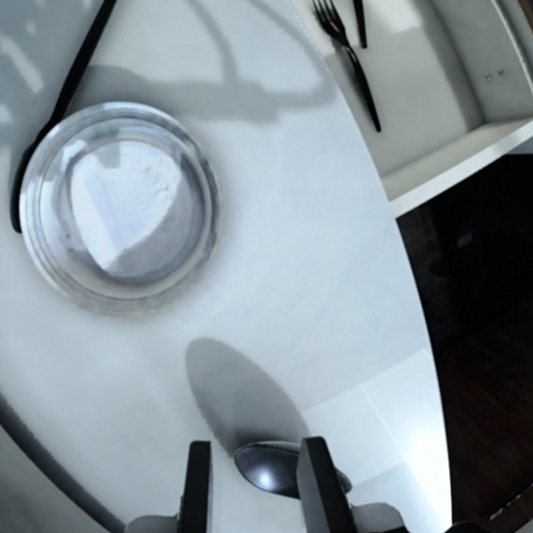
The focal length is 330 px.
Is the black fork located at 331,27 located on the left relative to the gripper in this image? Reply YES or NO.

NO.

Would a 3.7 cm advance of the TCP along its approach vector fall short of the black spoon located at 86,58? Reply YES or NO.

YES.

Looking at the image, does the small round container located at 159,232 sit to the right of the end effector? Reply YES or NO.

NO.

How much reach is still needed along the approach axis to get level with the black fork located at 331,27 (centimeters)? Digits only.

22.5

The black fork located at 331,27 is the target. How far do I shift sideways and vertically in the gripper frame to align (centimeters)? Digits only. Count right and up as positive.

(9.1, 23.9)

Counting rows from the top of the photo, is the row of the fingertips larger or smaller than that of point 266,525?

Smaller.

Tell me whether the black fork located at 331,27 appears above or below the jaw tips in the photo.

Above.

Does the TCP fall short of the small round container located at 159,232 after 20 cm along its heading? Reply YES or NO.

NO.

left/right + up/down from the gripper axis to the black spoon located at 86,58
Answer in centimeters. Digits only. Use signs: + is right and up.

(-7.7, 14.4)

